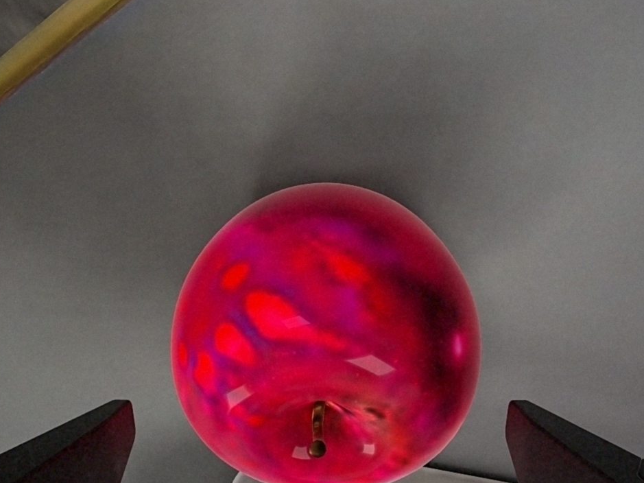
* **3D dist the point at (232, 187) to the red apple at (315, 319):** 71 millimetres
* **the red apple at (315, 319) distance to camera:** 131 millimetres
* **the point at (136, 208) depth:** 195 millimetres
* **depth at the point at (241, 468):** 158 millimetres
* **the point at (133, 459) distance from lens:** 277 millimetres
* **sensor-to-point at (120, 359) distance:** 238 millimetres
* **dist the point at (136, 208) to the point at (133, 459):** 137 millimetres
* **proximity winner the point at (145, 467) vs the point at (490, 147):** the point at (490, 147)
